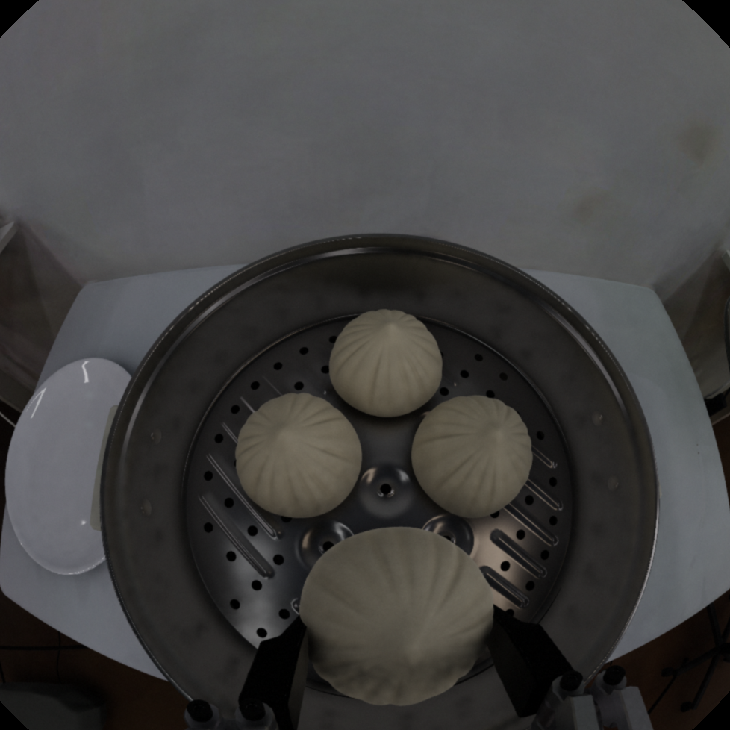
Which one's nearer, point [367, 139] or point [337, 390]? Point [337, 390].
Which one's nearer, point [418, 1] or point [577, 616]? Point [577, 616].
Which one's nearer, point [181, 567] or point [281, 14]? Point [181, 567].
Which one's nearer, point [275, 74] or the white steamed baozi near [362, 372]? The white steamed baozi near [362, 372].
